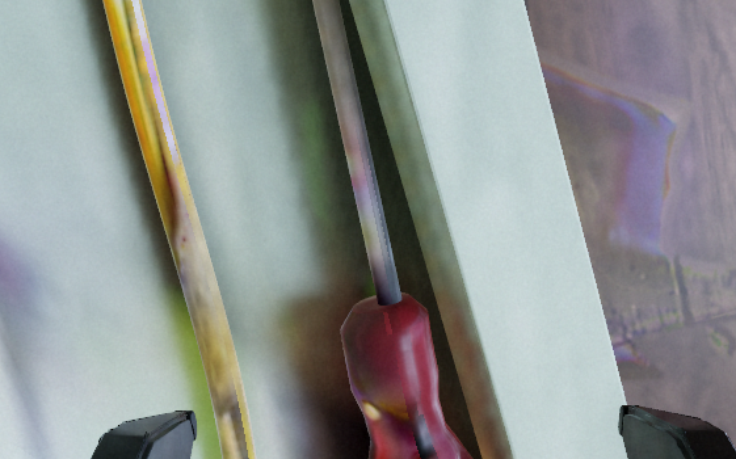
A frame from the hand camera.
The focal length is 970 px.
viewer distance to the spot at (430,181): 202 mm
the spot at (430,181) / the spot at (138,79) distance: 65 mm
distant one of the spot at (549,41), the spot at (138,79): the spot at (549,41)
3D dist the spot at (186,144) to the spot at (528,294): 82 mm
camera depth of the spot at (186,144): 216 mm
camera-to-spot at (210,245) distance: 221 mm
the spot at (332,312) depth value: 230 mm
